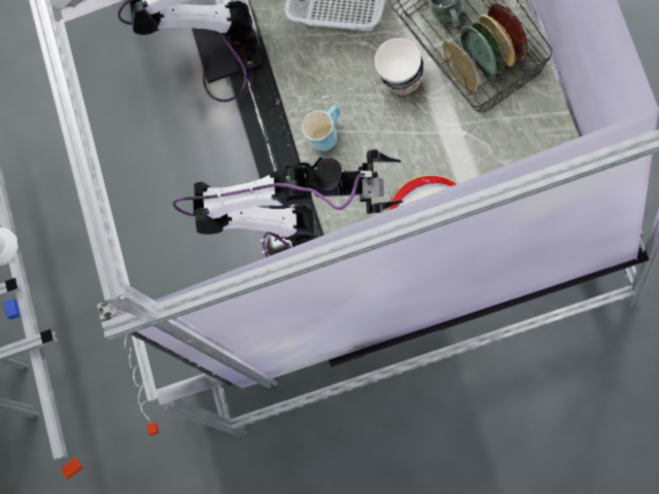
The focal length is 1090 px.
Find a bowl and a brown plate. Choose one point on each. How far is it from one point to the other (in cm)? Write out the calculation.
Bowl: pixel (390, 62), depth ≈ 288.0 cm
Brown plate: pixel (462, 57), depth ≈ 282.7 cm
Difference in the image plane ≈ 18.4 cm
Depth difference = 288.0 - 282.7 = 5.3 cm
Straight-line distance = √(difference in the image plane² + depth difference²) = √(18.4² + 5.3²) = 19.1 cm
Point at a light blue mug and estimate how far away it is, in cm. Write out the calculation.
Pixel: (317, 122)
Opposite edges: (317, 149), (321, 111)
Apparent size = √((321 - 317)² + (149 - 111)²) = 38 px
Physical size ≈ 10.1 cm
Depth = focal length × physical size / apparent size = 1090 × 10.1 / 38 = 289.7 cm
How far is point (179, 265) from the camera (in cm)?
291.9
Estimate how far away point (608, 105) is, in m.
2.412
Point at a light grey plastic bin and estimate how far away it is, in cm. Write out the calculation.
Pixel: (293, 15)
Opposite edges: (285, 15), (382, 15)
Apparent size = 382 - 285 = 97 px
Physical size ≈ 26.2 cm
Depth = focal length × physical size / apparent size = 1090 × 26.2 / 97 = 294.4 cm
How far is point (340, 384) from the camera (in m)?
3.354
